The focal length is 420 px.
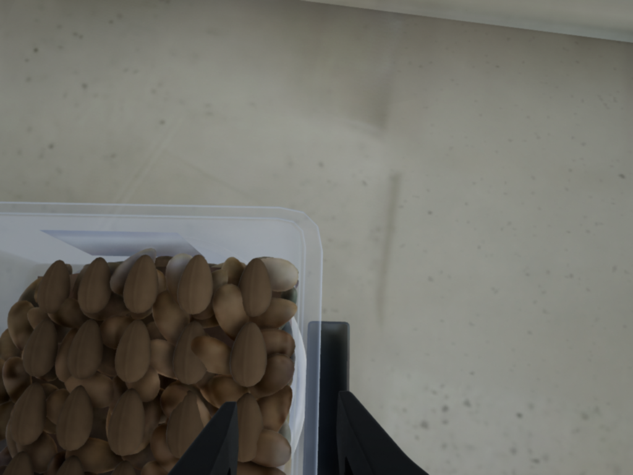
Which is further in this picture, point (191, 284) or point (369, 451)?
point (191, 284)

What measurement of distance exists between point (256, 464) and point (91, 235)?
0.363 ft

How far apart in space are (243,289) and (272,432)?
0.178ft

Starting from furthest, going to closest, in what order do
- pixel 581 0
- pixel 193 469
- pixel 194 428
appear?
1. pixel 581 0
2. pixel 194 428
3. pixel 193 469

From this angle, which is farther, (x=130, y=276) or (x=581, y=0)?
(x=581, y=0)

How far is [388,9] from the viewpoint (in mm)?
314

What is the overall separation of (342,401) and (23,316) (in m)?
0.175

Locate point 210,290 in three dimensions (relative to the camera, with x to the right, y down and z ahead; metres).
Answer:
(-0.042, 0.021, 0.168)

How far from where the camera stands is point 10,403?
0.188 m

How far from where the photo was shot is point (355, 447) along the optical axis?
82 mm

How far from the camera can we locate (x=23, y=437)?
0.170 metres

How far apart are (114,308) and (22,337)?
0.181ft

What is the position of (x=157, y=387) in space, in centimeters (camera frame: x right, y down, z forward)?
(-6.3, 5.9, 16.7)

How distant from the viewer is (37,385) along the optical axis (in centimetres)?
17.7

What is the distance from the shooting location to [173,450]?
0.156 meters

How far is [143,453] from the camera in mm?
167

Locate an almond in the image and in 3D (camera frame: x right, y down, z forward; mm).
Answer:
[193,295], at (-48, 23, 165)

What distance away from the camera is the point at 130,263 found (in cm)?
17.9
